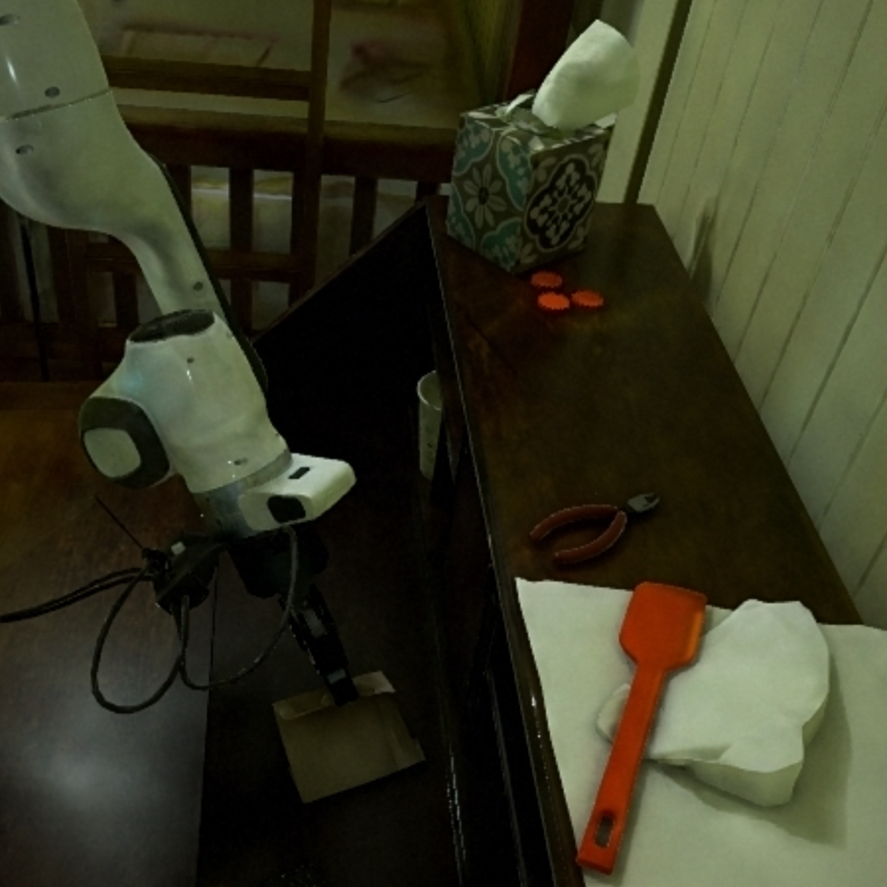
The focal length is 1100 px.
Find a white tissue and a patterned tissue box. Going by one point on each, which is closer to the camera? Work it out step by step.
White tissue: pixel (748, 728), depth ~ 71.5 cm
Patterned tissue box: pixel (523, 204), depth ~ 110.8 cm
Depths: 71.5 < 110.8
Answer: white tissue
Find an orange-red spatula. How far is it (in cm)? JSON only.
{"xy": [667, 631], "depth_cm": 79.4}
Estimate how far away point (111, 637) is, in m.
1.11
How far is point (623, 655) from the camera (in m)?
0.79
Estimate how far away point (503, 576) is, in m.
0.84
